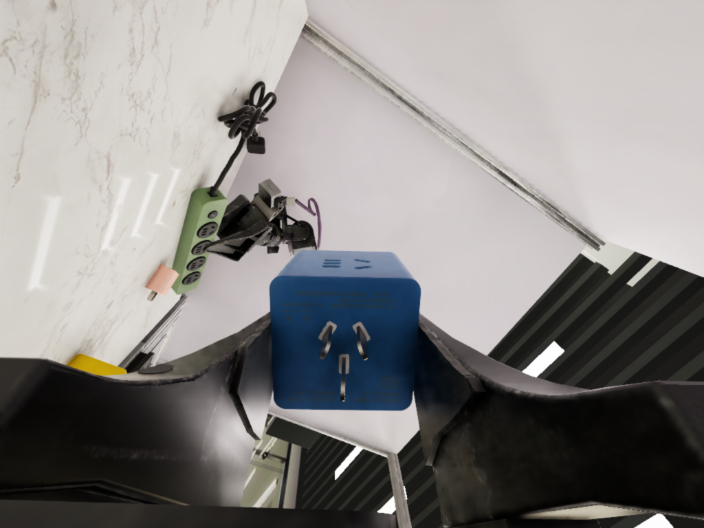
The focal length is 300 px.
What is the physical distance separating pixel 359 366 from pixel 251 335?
0.154ft

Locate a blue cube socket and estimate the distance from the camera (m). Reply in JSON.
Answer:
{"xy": [364, 350], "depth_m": 0.105}

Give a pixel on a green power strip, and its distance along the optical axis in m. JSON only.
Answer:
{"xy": [192, 243], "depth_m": 0.504}

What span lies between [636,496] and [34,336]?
393 mm

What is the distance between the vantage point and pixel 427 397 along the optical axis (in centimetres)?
11.0

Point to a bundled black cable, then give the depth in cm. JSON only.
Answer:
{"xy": [245, 122], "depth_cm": 45.1}

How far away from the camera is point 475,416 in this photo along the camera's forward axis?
0.076 m

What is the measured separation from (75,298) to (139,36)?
0.818ft

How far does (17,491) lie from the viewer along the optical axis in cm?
3.2

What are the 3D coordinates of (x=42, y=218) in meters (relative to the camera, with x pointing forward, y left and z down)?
(0.206, 0.212, -0.031)

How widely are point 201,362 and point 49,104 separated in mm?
196

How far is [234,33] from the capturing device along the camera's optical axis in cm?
32.9

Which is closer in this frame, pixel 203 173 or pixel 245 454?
pixel 245 454

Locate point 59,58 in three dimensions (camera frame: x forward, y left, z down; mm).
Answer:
(161, 156, -110)

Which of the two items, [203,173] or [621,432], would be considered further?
[203,173]

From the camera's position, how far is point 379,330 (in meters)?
0.122

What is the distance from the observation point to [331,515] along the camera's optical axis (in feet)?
0.080

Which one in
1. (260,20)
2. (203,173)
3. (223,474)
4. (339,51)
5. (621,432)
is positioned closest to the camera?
(621,432)

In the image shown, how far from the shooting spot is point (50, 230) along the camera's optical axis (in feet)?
0.720

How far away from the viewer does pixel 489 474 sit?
0.069 m

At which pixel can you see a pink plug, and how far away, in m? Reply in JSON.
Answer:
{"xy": [159, 278], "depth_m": 0.478}
